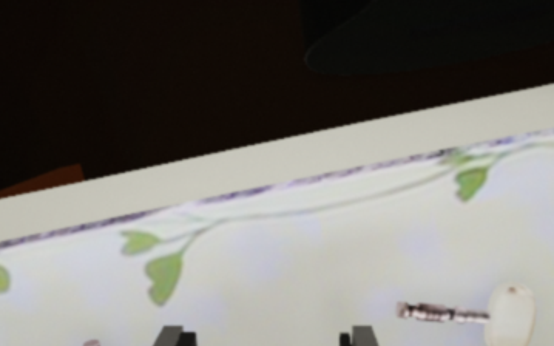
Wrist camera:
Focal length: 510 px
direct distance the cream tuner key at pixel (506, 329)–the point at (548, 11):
56 cm.
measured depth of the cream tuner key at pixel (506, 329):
15 cm.
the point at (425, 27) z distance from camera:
59 cm.
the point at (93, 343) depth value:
16 cm.
